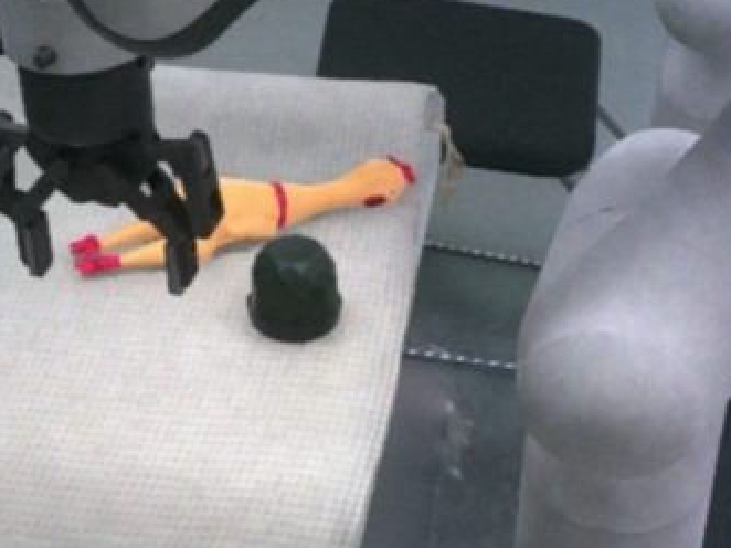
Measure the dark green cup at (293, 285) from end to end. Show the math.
True size ~ 8.0 cm
Edges: (293, 234), (293, 327)
Size in pixels = 327 - 234 = 93 px
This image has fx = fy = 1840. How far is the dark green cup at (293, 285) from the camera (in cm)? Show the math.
Depth = focal length * true size / size in pixels = 1840 * 8.0 / 93 = 158.3 cm
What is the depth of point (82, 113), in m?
1.028
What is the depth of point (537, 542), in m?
1.086
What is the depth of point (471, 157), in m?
2.368
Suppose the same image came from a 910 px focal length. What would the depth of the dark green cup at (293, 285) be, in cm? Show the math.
Depth = focal length * true size / size in pixels = 910 * 8.0 / 93 = 78.3 cm
